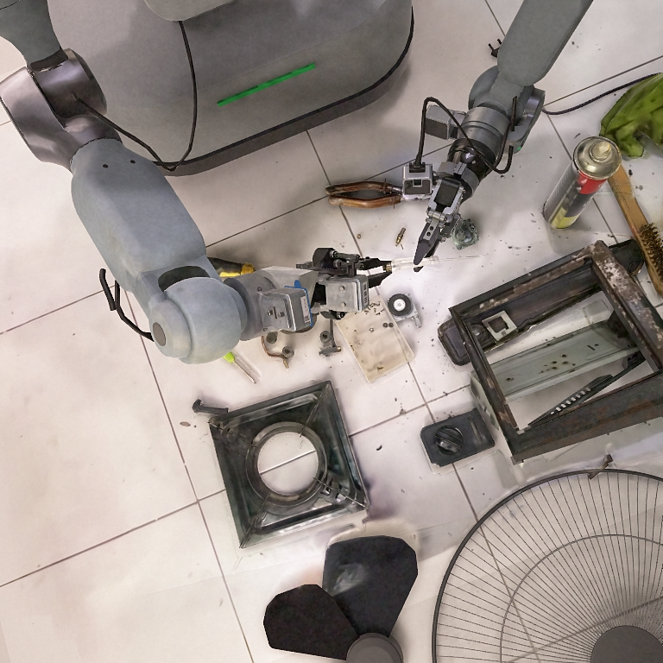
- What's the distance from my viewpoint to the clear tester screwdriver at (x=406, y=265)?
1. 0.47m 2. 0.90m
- 2
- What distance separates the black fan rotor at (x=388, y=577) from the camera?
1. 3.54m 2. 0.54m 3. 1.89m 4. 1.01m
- 4
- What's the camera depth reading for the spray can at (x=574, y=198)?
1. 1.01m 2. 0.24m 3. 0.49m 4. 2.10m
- 1
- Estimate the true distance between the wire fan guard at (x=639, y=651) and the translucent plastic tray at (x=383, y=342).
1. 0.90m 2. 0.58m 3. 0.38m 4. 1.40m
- 2
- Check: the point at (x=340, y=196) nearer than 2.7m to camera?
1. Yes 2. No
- 1
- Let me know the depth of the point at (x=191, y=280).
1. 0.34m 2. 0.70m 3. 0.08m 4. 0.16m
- 2
